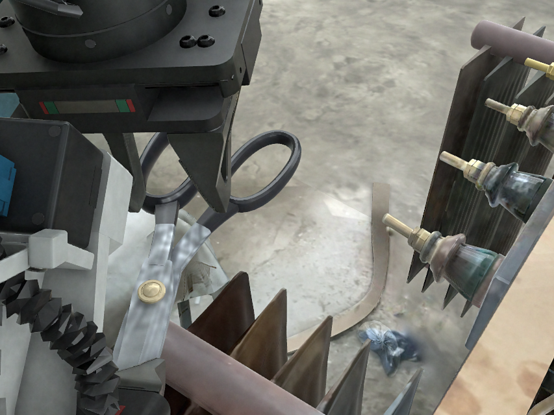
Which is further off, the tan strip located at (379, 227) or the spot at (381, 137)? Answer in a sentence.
That's the spot at (381, 137).

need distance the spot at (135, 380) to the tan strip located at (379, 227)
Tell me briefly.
Around 63.1 in.

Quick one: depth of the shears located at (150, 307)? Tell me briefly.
10.7 in or so.

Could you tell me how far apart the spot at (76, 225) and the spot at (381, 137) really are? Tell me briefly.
Close to 78.2 in.

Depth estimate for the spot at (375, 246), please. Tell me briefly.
Maybe 66.4 in.

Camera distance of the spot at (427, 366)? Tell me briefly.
About 55.8 in.

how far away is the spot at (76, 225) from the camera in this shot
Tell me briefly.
Roughly 5.9 in from the viewpoint.

